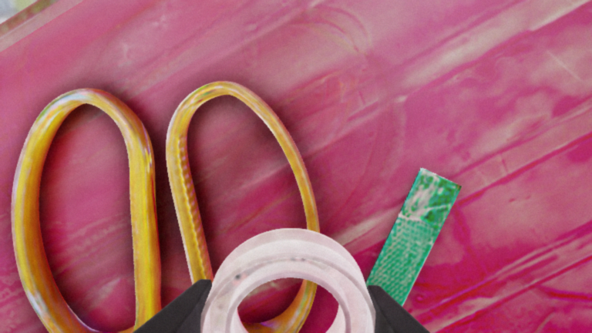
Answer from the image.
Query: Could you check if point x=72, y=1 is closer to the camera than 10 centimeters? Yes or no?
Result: no
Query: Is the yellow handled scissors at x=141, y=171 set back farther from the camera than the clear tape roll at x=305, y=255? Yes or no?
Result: yes
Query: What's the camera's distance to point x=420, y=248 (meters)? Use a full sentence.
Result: Point x=420, y=248 appears at a camera distance of 0.16 meters.
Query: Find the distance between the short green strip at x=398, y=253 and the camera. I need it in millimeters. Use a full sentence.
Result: The estimated depth of the short green strip at x=398, y=253 from the camera is 157 millimeters.
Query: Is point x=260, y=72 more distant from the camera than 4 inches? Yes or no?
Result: yes
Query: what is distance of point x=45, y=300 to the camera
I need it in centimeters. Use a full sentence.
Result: Measured from the camera, point x=45, y=300 is 15 centimeters away.
